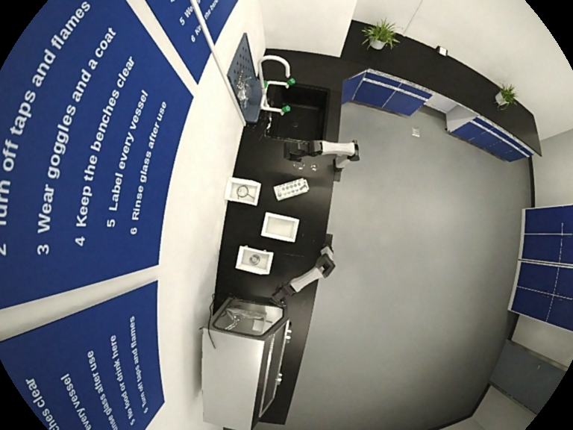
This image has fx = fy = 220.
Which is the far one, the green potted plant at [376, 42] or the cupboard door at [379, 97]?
Probably the cupboard door.
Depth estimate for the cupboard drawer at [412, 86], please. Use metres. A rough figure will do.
Close to 1.7 meters.
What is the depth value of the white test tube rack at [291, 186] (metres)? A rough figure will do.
1.6 meters.
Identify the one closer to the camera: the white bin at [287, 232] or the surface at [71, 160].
The surface at [71, 160] is nearer the lens.
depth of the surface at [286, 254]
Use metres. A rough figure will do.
The depth is 1.5 meters.
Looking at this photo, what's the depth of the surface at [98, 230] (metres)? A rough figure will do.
0.4 meters.
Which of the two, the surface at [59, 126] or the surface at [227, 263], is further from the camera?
The surface at [227, 263] is deeper.
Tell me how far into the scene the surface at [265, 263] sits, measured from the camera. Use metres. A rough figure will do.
That's 1.5 meters.
